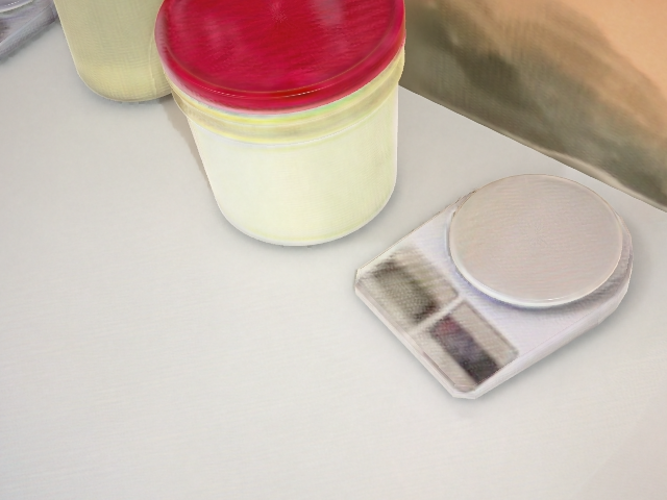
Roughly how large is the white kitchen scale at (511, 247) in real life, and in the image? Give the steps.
Physical size ~ 21.2 cm
Opposite edges: (405, 346), (610, 206)
Size in pixels = sqrt((610 - 405)**2 + (346 - 206)**2) = 248 px
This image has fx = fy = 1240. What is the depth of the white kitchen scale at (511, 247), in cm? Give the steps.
Depth = focal length * physical size / size in pixels = 1240 * 21.2 / 248 = 106.0 cm
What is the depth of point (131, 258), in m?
1.101
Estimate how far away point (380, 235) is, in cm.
109.1
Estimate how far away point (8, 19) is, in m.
1.312
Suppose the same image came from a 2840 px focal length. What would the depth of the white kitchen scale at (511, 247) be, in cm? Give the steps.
Depth = focal length * physical size / size in pixels = 2840 * 21.2 / 248 = 242.8 cm
